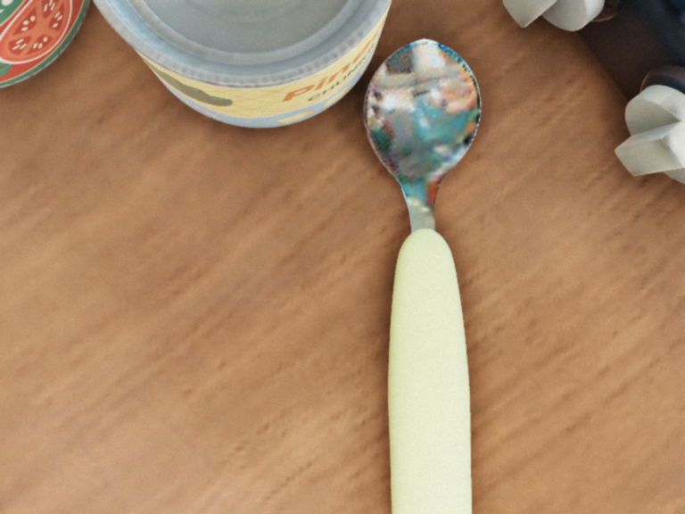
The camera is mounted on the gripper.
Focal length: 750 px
Q1. Find the distance between the spoon near x=424, y=420 and the camera.
A1. 189 millimeters.

Q2. What is the distance between the camera and the spot at x=413, y=228?
A2. 198 millimeters.

Q3. Can you tell how far the spot at x=223, y=171 is from the camera?
A3. 200 millimeters.

Q4. am i right that the spot at x=317, y=308 is further from camera than the spot at x=188, y=82
A4. Yep.

Q5. Camera distance of the spot at x=584, y=68?
A5. 206 millimeters.

Q6. Work out how far the spot at x=651, y=242 is from the camera's viewpoint.
A6. 207 millimeters.

Q7. Tell me how far into the scene the spot at x=220, y=268 sits, measured from the camera.
A7. 201 millimeters.

